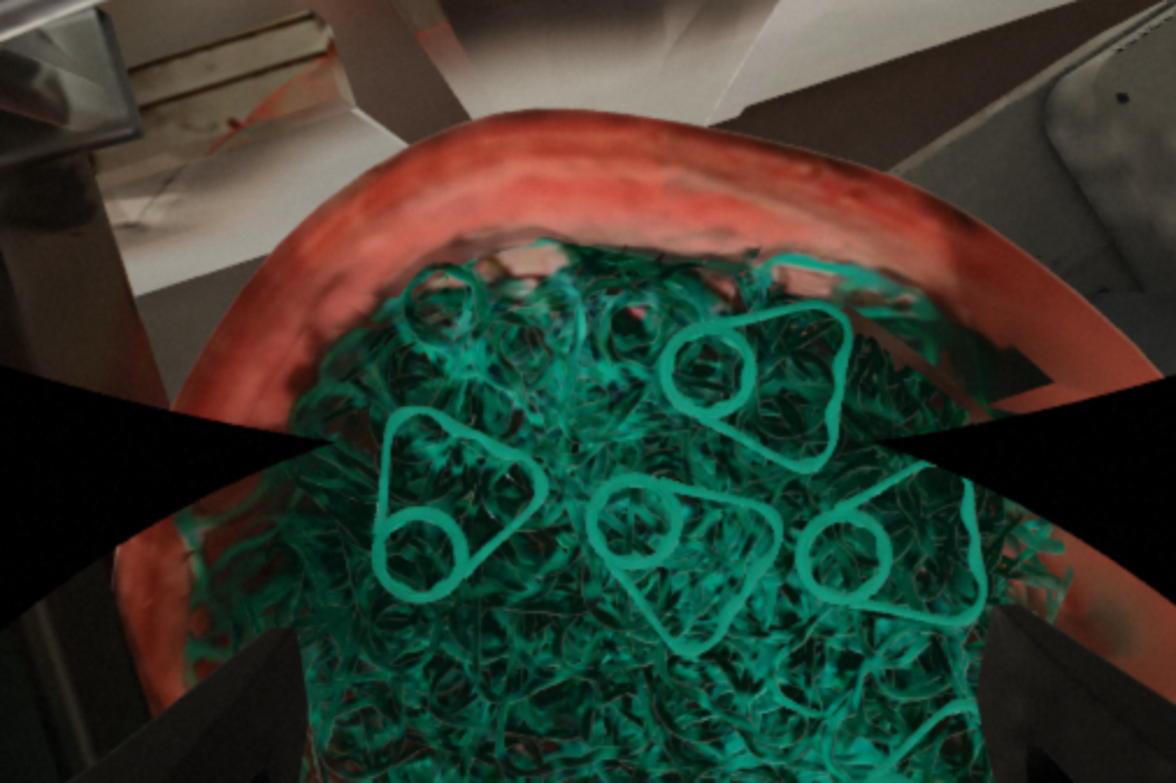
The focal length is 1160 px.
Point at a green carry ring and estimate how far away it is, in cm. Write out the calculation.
Location: (675, 512)
Endpoints: (595, 493), (747, 595)
Span in the image = √((747 - 595)² + (595 - 493)²) = 183 px
Real span ≈ 6.2 cm
Distance from the camera = focal length × real span / span in the image = 1160 × 6.2 / 183 = 39.3 cm
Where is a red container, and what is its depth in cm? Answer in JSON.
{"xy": [426, 189], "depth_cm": 38.0}
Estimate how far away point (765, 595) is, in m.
0.432
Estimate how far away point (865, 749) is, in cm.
43.6
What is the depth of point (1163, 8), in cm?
105.0
